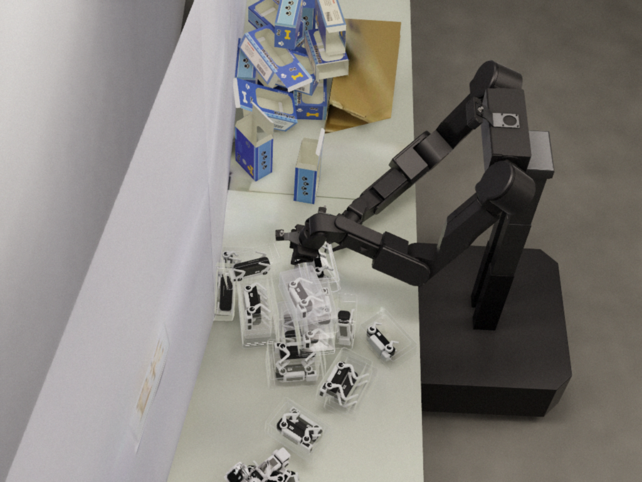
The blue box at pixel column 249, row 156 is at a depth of 3.57 metres.
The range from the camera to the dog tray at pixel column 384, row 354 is 3.22 metres.
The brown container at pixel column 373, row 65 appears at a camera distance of 3.86 metres.
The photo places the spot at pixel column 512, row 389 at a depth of 3.80 metres.
